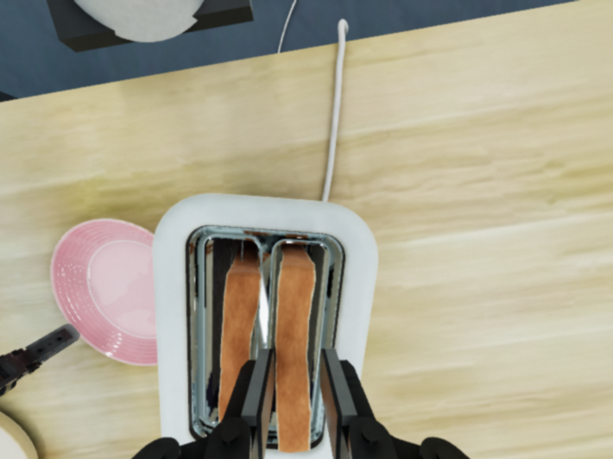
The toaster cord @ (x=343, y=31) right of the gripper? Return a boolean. True
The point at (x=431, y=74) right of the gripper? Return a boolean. True
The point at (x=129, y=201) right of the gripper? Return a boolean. False
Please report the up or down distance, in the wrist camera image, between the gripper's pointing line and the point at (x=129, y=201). 8.4 cm up
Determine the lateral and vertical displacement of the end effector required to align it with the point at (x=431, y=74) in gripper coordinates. 15.3 cm right, 22.4 cm up
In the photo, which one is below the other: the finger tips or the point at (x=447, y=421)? The point at (x=447, y=421)
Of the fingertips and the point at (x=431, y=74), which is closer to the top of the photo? The point at (x=431, y=74)
